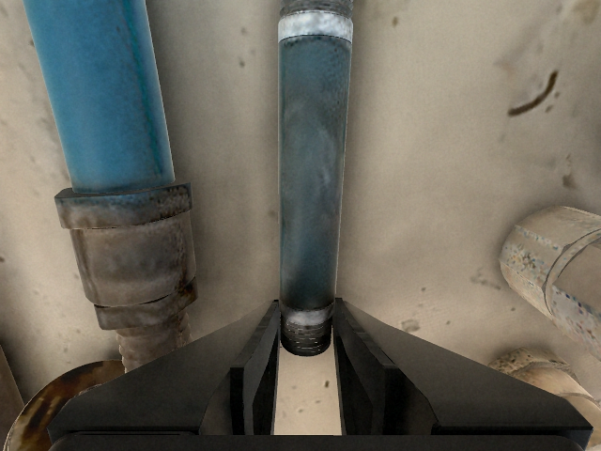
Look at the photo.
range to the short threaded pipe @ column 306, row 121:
84 millimeters
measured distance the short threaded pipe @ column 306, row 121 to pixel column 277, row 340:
74 millimeters
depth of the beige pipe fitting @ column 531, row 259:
105 millimeters
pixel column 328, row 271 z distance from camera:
101 millimeters
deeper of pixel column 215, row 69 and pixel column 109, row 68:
pixel column 215, row 69
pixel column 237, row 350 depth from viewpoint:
62 millimeters
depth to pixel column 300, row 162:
88 millimeters
